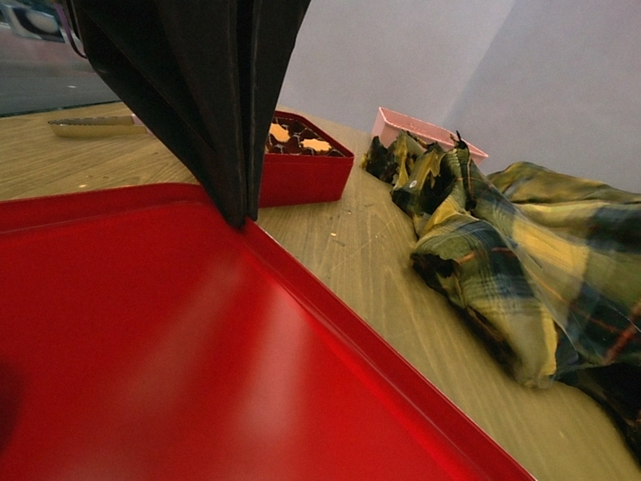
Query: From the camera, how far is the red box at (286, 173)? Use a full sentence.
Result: The camera sees the red box at (286, 173) at a depth of 21.0 cm.
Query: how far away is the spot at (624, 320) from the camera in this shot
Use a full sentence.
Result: The photo places the spot at (624, 320) at a depth of 14.1 cm.
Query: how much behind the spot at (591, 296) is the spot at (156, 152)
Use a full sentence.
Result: The spot at (156, 152) is more remote from the camera than the spot at (591, 296) by 10.4 cm.
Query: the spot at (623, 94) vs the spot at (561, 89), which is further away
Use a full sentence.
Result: Between the spot at (623, 94) and the spot at (561, 89), the greater distance from the camera belongs to the spot at (561, 89).
